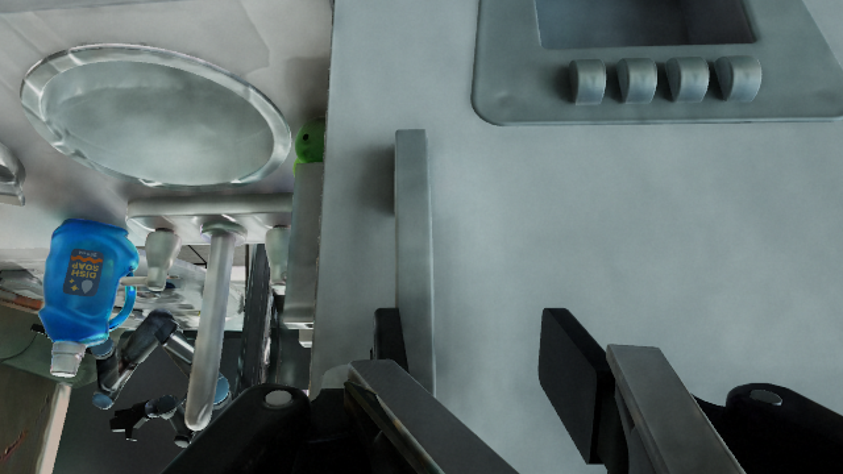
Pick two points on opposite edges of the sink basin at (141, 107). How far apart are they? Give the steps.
Actual size ≈ 16.2 cm
Opposite edges: (20, 87), (289, 147)
Size in the image = √((289 − 20)² + (147 − 87)²) = 276 px
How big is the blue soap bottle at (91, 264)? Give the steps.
Actual size ≈ 10.2 cm
Opposite edges: (82, 343), (97, 221)
Size in the image = √((97 − 82)² + (343 − 221)²) = 123 px
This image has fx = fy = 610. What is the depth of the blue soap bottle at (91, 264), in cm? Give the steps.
Depth = focal length × actual size / size in the image = 610 × 10.2 / 123 = 50.6 cm
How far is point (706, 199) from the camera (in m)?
0.21
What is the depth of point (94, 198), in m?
0.49
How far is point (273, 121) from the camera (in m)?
0.38
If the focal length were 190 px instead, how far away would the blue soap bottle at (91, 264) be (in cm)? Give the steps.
Depth = focal length × actual size / size in the image = 190 × 10.2 / 123 = 15.8 cm
